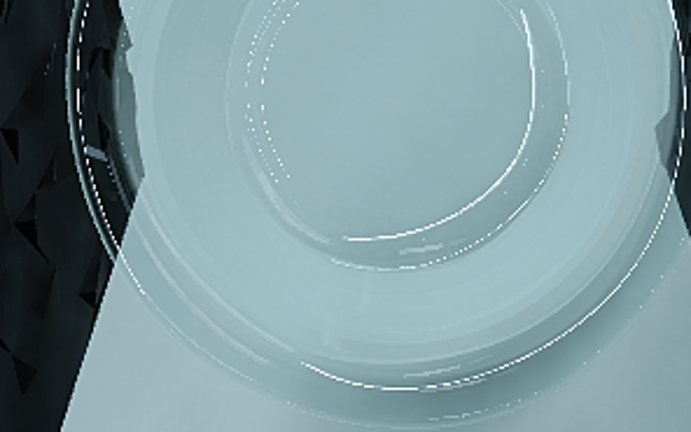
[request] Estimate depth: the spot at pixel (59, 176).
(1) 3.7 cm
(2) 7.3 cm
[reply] 2
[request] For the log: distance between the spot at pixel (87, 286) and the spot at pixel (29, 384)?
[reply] 1.4 cm
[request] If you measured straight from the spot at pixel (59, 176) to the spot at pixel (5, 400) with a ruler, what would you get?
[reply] 1.5 cm
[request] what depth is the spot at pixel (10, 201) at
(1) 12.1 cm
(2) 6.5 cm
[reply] 2
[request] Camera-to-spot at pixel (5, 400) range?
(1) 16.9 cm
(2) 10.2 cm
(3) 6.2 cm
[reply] 3
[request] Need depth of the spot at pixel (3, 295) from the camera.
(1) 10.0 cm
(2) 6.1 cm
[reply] 2
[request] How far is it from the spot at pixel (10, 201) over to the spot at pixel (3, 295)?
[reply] 0.6 cm
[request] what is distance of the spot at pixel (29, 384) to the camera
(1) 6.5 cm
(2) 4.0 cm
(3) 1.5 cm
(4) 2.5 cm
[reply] 1
